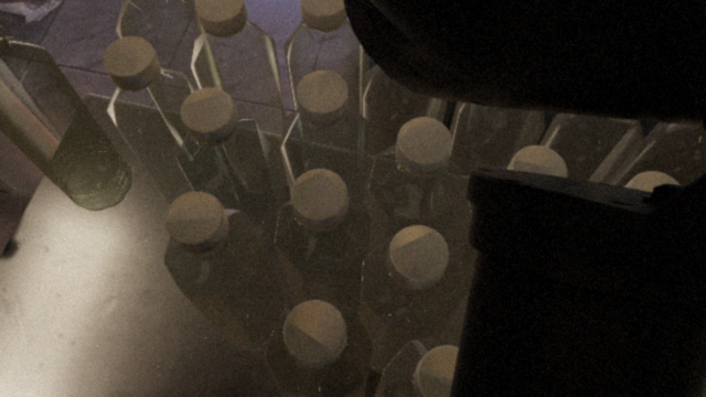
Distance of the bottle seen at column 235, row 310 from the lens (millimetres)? 362 mm
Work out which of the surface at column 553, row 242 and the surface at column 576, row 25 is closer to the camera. The surface at column 576, row 25
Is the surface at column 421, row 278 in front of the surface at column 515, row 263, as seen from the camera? Nope
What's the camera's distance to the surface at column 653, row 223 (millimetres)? 126 mm
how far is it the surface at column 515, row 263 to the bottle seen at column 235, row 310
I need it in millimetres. 236 mm
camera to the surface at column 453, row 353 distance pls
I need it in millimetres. 272 mm
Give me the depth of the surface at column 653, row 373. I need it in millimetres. 154 mm
